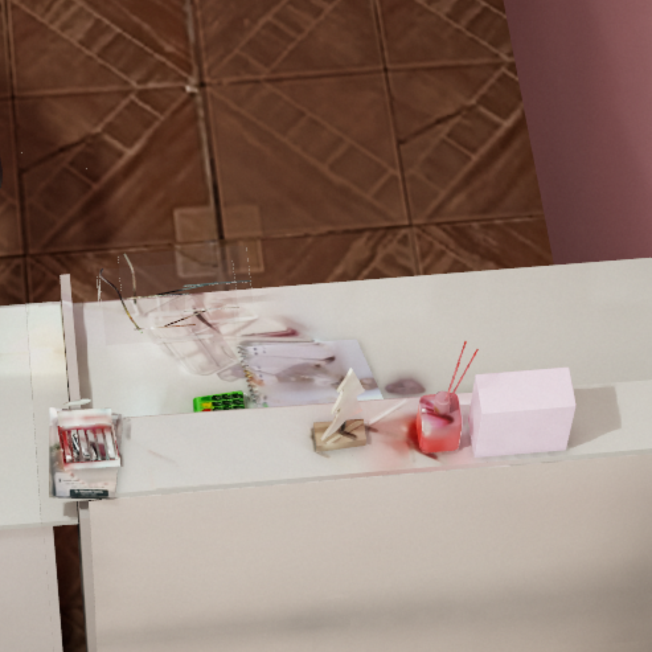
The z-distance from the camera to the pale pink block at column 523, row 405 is 4.27 m.
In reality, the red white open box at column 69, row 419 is 0.08 m wide.
